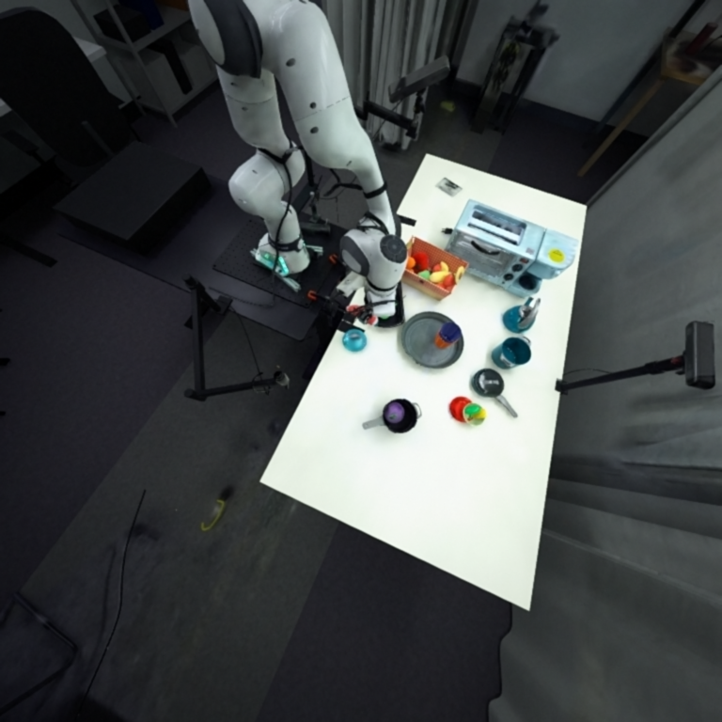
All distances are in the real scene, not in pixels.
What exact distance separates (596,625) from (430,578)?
0.713 m

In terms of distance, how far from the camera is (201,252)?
1.043 metres

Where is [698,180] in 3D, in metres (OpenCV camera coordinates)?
(1.617, -0.864, 1.146)

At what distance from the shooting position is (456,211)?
4.041ft

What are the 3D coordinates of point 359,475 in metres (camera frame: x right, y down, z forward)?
(-0.005, 0.388, 0.811)

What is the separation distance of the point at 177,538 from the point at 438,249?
6.782 feet

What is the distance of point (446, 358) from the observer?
37.66 inches

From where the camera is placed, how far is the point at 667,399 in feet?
3.306

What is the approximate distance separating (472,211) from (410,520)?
3.905 ft

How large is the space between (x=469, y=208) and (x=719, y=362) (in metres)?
1.090

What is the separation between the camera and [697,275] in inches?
41.30

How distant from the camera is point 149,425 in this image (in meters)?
1.559

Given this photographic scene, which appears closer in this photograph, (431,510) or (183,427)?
(431,510)

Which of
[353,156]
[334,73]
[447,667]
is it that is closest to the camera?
[334,73]

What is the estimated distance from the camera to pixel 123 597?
4.185 ft

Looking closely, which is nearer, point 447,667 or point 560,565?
point 560,565

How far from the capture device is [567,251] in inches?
35.52
